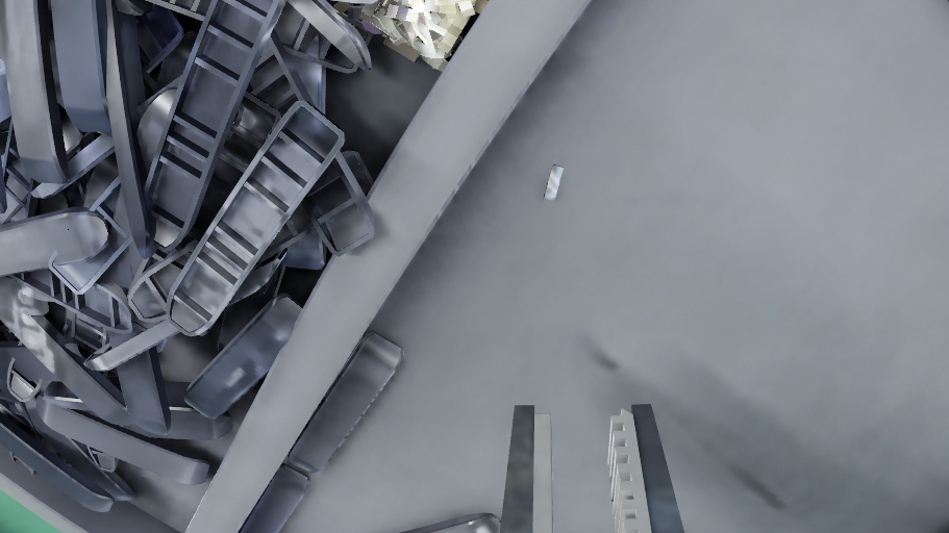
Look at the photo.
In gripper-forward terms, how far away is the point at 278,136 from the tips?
0.016 metres
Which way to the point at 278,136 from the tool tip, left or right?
left
